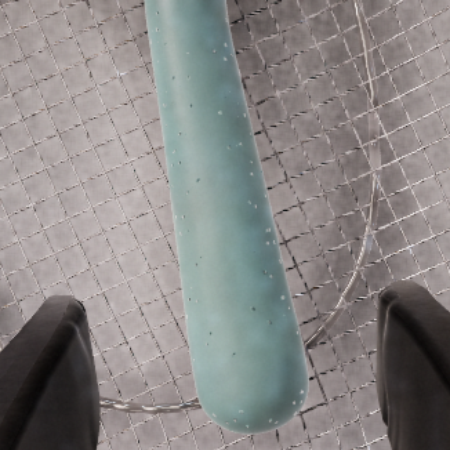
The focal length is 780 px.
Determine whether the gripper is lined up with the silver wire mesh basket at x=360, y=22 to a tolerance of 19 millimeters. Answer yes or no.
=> No.
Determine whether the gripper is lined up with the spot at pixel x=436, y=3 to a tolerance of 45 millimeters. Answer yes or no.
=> No.
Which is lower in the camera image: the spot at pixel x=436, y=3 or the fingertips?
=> The fingertips.
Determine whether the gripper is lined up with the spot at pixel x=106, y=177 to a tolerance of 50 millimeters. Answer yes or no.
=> Yes.
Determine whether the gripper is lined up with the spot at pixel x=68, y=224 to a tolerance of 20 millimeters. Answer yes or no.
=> No.
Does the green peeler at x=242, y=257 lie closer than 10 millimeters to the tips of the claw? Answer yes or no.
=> No.
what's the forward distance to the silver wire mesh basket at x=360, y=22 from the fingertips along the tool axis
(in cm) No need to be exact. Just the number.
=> 7
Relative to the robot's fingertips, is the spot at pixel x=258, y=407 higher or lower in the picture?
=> Lower.
